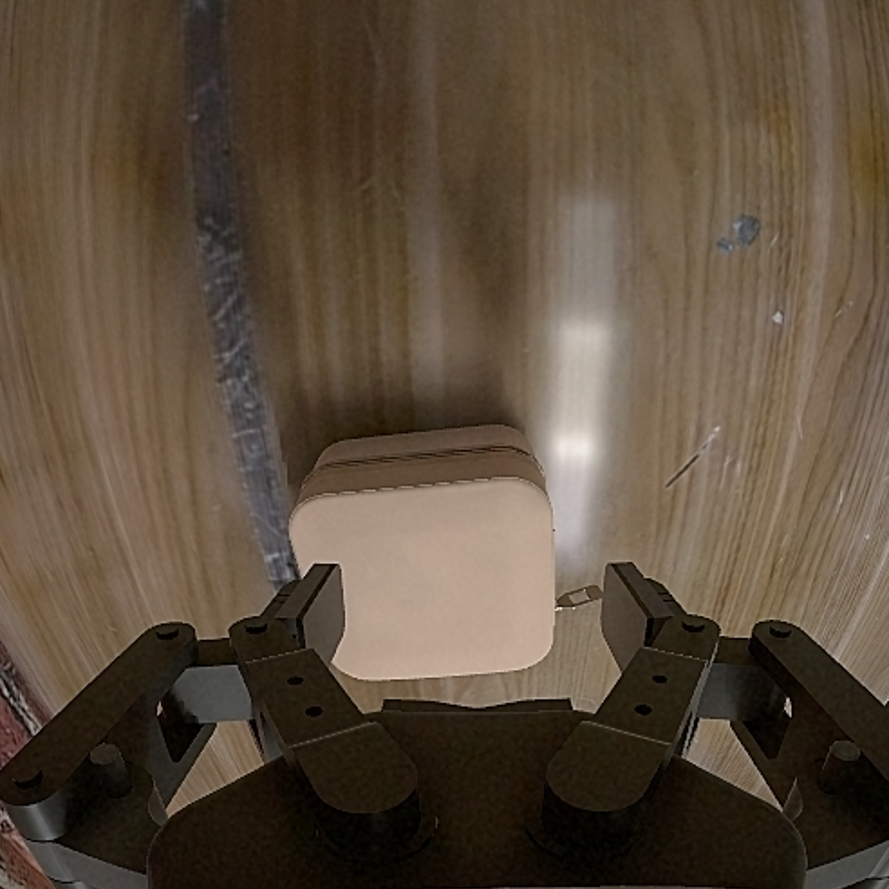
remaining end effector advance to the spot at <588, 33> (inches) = 1.9
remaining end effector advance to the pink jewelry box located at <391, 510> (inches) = 1.6
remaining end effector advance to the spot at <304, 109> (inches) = 2.1
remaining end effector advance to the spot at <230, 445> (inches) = 3.4
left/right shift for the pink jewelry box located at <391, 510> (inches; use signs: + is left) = 1.1
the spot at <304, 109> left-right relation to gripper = left
